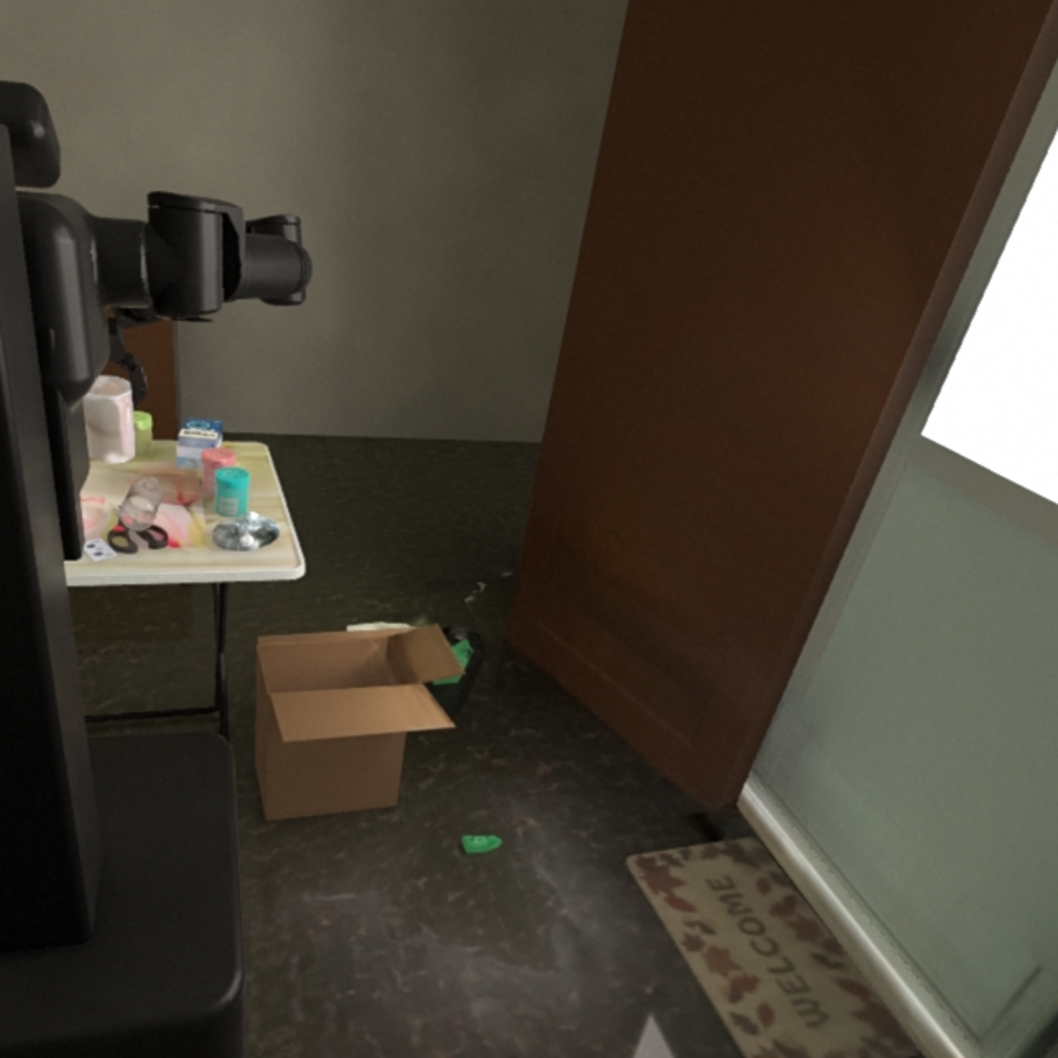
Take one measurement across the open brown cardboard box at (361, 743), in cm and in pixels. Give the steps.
True size ≈ 41.7 cm
Endpoints: (354, 630), (366, 809)
Apparent size = √((366 − 354)² + (809 − 630)²) = 179 px
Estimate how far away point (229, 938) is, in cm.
125.2
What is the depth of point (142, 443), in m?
1.747
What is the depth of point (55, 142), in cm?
101.6
